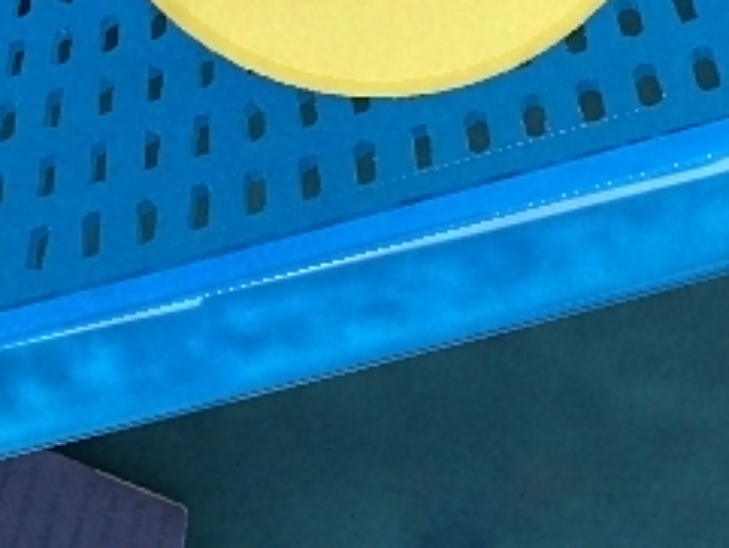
Of the two, the surface at (264, 280) and the surface at (494, 7), the one nearest the camera is the surface at (494, 7).
The depth at the surface at (612, 189) is 29 cm.
Between the surface at (240, 258) and the surface at (361, 7), the more distant from the lens is the surface at (240, 258).
The surface at (297, 149) appears at a camera distance of 31 cm.
The Euclidean distance from the surface at (264, 280) to the surface at (612, 189) measures 5 cm.
The distance between the lens and the surface at (55, 340) is 30 cm.
